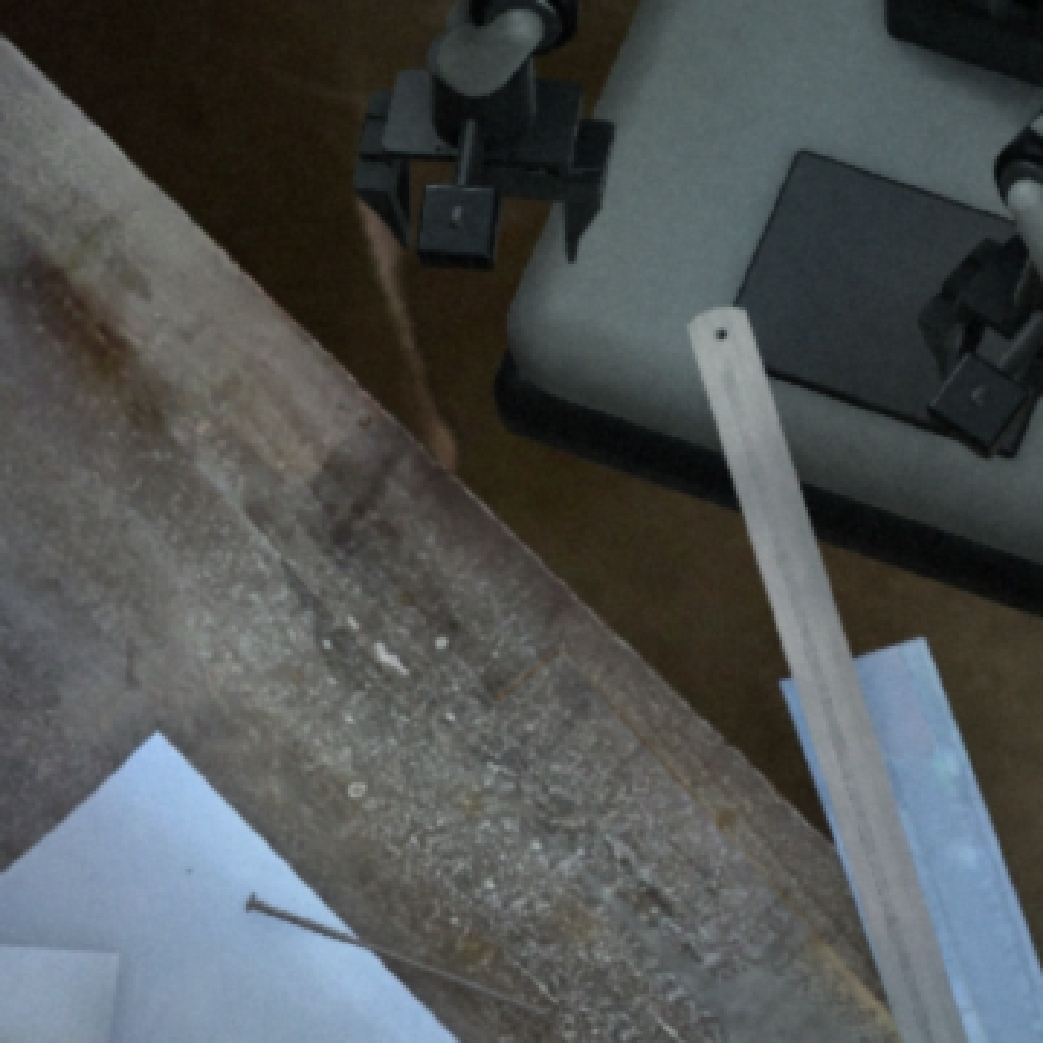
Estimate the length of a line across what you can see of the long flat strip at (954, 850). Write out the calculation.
True size ≈ 4.2 cm
Edges: (915, 864), (996, 837)
Size in pixels = sqrt((996 - 915)^2 + (864 - 837)^2) = 85 px
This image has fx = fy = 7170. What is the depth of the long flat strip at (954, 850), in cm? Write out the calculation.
Distance = focal length * true size / size in pixels = 7170 * 4.2 / 85 = 354.3 cm
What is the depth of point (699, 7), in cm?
453.4
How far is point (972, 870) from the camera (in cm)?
349.8
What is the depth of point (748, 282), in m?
4.459
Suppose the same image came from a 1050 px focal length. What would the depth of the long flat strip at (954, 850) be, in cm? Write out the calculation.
Distance = focal length * true size / size in pixels = 1050 * 4.2 / 85 = 51.9 cm
